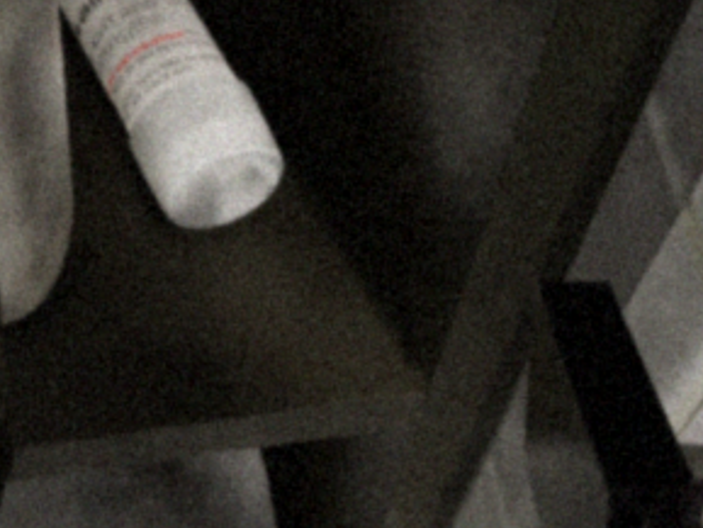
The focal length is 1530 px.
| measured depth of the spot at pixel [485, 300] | 10.9 in |
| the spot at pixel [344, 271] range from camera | 12.8 in |
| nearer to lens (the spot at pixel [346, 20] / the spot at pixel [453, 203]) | the spot at pixel [453, 203] |
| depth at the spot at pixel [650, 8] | 8.1 in |
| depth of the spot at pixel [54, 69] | 10.2 in |
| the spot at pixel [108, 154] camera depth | 13.1 in |
